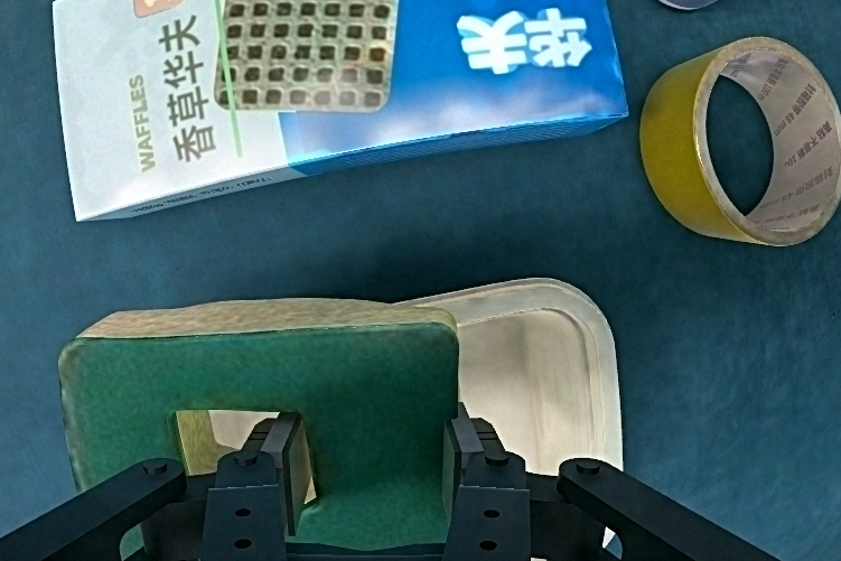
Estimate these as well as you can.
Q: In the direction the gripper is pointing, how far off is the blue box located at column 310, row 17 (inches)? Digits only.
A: 2.0
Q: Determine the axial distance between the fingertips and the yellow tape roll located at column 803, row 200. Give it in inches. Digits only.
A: 2.8
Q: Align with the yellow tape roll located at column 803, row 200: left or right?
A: right
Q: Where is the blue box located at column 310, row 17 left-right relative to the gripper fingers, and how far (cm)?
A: left 2.3
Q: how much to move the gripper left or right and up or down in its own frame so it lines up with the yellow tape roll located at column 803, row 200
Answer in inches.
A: right 7.8, then up 3.0
